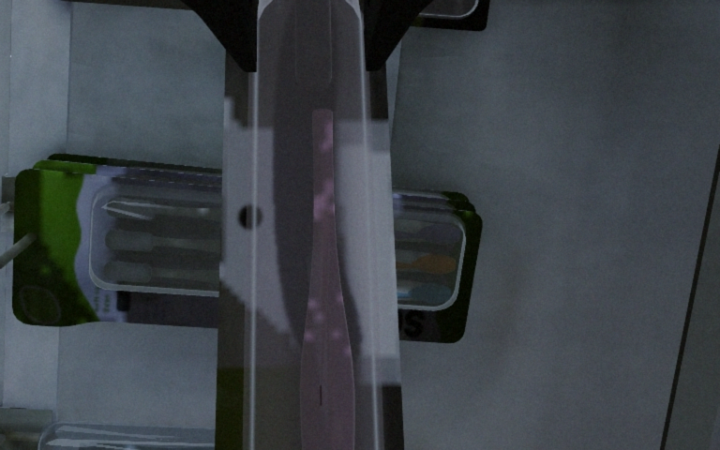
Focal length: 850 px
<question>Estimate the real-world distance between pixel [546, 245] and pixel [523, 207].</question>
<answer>30 mm</answer>
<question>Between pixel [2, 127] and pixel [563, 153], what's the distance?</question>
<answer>344 mm</answer>
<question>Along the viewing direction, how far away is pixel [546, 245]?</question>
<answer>551 mm</answer>
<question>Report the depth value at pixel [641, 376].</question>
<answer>580 mm</answer>
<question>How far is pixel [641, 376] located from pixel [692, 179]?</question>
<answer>139 mm</answer>
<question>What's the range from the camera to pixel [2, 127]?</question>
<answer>503 mm</answer>
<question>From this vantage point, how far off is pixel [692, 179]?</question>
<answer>549 mm</answer>
